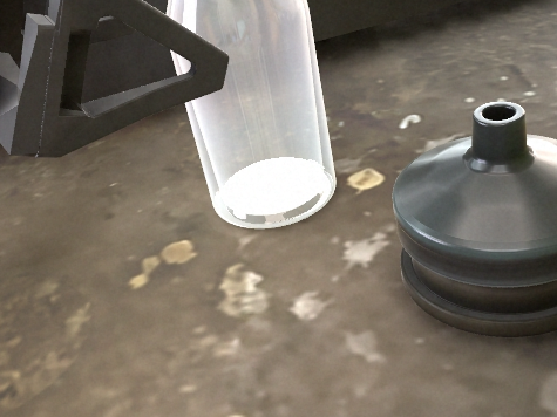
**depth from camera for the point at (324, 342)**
The point at (324, 342) sits about 304 millimetres away.

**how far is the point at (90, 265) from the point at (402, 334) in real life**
The distance is about 170 millimetres.

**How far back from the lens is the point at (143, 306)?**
343 millimetres, roughly.

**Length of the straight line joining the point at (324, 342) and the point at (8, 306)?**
~166 millimetres

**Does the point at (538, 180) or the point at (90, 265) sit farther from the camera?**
The more distant is the point at (90, 265).

